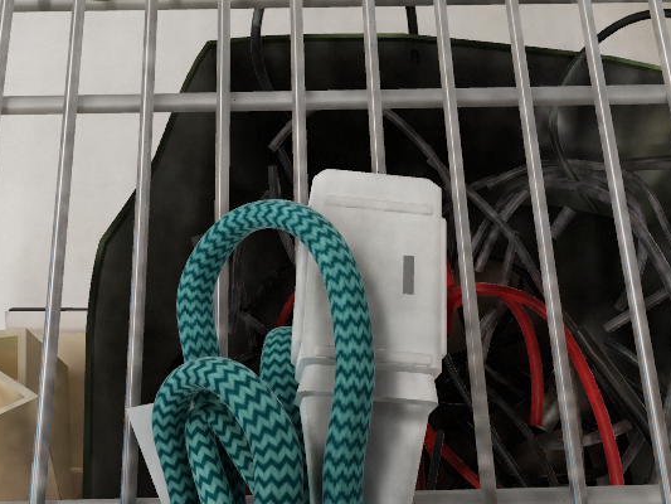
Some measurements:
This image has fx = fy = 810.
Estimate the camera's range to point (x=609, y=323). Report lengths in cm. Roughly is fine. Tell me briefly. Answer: Measured from the camera, point (x=609, y=323) is 34 cm away.
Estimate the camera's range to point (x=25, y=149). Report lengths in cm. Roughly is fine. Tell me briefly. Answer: Measured from the camera, point (x=25, y=149) is 98 cm away.
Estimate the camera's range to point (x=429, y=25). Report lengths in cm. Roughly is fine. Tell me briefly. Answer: Measured from the camera, point (x=429, y=25) is 106 cm away.
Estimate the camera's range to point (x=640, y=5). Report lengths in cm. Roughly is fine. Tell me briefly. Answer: Measured from the camera, point (x=640, y=5) is 108 cm away.
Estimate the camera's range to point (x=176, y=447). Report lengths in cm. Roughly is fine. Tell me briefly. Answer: Measured from the camera, point (x=176, y=447) is 15 cm away.
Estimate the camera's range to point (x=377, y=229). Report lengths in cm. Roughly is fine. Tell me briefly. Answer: Measured from the camera, point (x=377, y=229) is 15 cm away.
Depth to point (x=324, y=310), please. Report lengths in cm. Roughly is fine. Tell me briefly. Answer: The range from the camera to point (x=324, y=310) is 14 cm.
